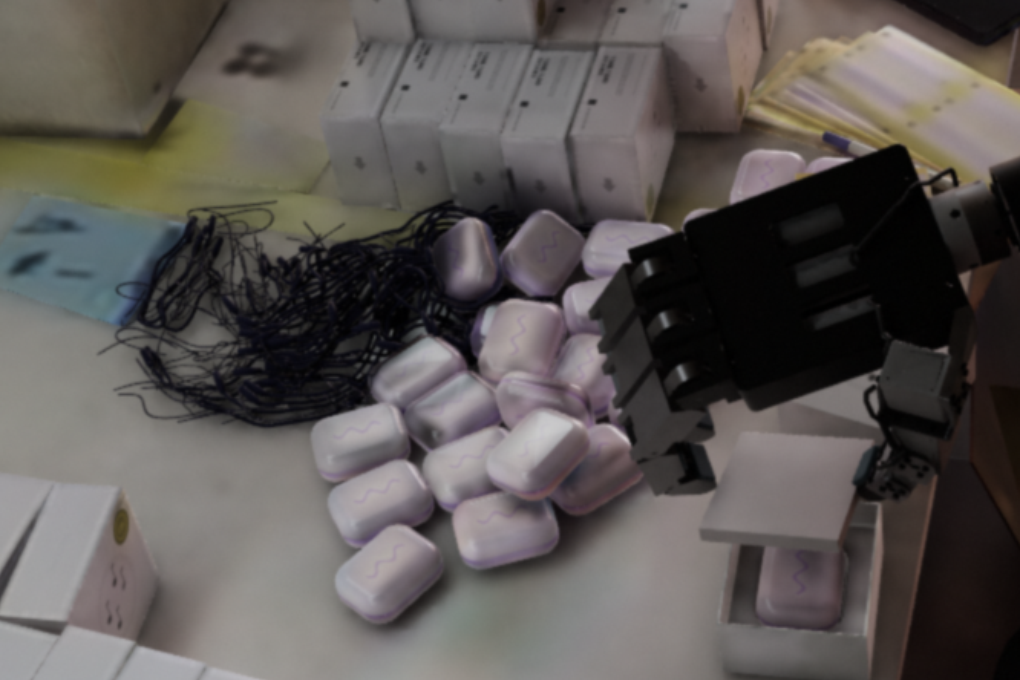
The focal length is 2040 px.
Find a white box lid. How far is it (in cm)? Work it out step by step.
Location: (775, 478)
Endpoints: (718, 484), (859, 496)
Size in the image = √((859 - 718)² + (496 - 484)²) = 142 px
Physical size ≈ 7.9 cm
Depth = focal length × physical size / size in the image = 2040 × 7.9 / 142 = 113.5 cm
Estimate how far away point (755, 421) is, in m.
1.304
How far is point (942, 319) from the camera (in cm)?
100.4
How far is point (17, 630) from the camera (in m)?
1.173
